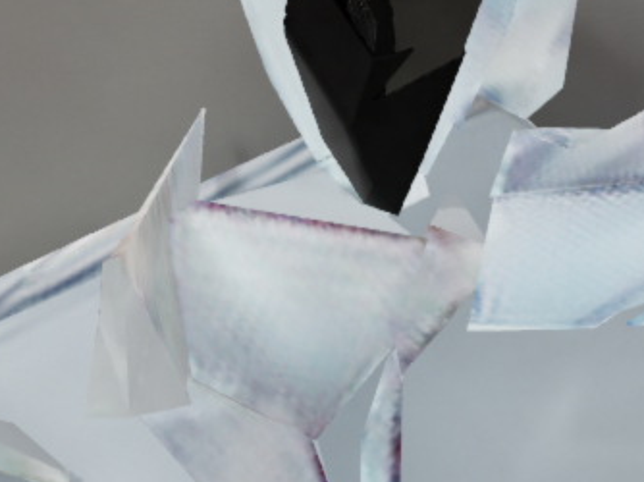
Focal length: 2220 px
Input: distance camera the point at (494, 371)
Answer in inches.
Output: 16 inches
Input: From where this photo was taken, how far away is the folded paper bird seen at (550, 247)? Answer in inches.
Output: 15 inches
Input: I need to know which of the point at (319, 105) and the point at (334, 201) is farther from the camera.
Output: The point at (334, 201)
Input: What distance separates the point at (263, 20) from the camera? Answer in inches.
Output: 17 inches
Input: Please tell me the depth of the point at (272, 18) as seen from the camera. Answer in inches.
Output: 17 inches
